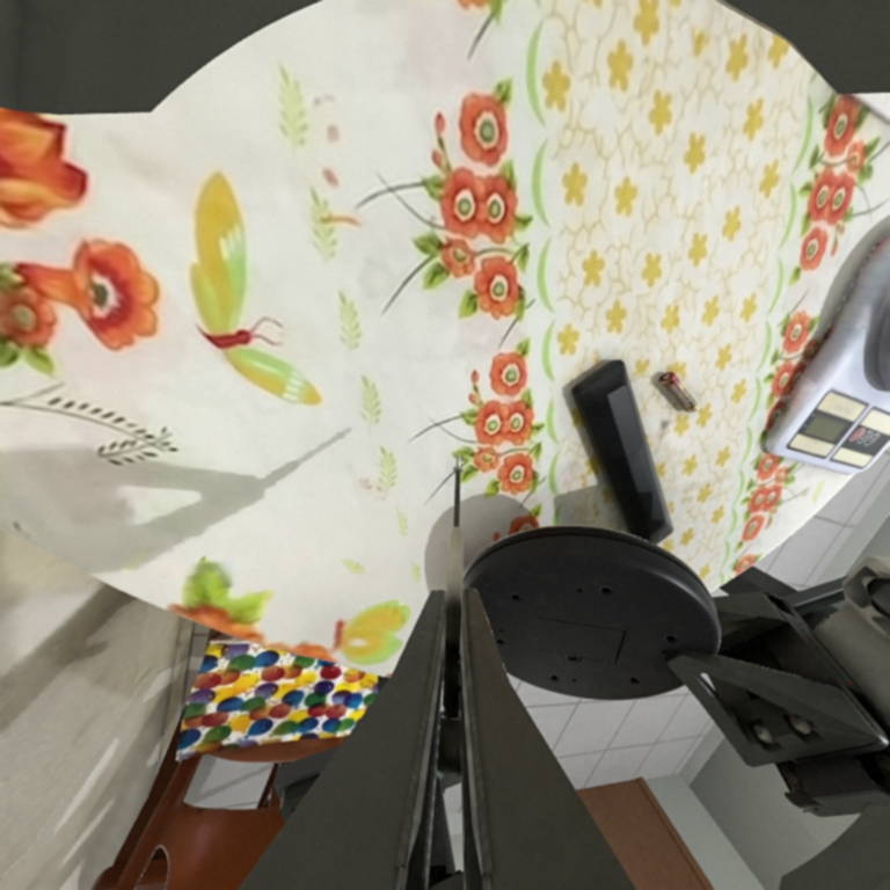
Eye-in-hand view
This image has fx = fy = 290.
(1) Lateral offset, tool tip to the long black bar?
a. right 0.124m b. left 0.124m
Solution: a.
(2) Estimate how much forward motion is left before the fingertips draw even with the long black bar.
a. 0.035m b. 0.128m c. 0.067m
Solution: b.
